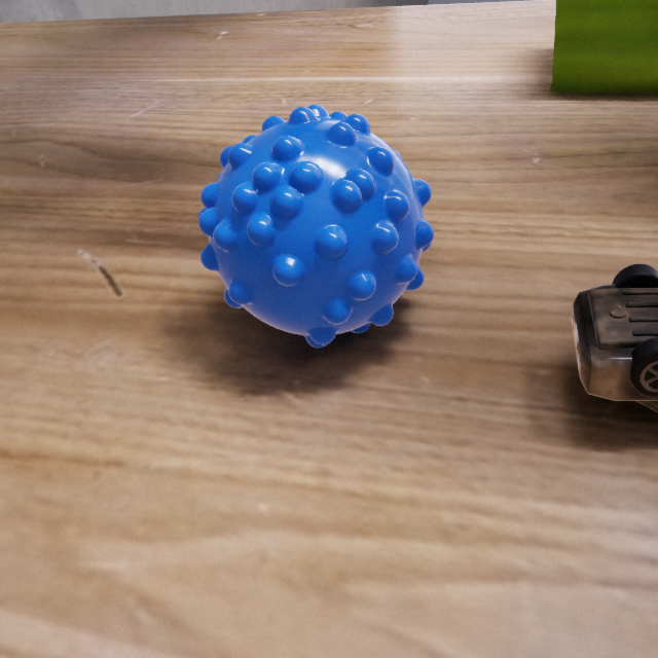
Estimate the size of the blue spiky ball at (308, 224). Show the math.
Real span ≈ 5.7 cm
Opposite edges: (233, 146), (393, 311)
Span in the image = sqrt((393 - 233)^2 + (311 - 146)^2) = 230 px
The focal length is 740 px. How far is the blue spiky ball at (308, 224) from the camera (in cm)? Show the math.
Distance from the camera = focal length * real span / span in the image = 740 * 5.7 / 230 = 18.3 cm
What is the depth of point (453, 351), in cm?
19.5
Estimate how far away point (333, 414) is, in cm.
18.3
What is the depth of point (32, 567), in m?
0.160
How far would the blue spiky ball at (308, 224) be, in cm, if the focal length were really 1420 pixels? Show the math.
Distance from the camera = focal length * real span / span in the image = 1420 * 5.7 / 230 = 35.2 cm
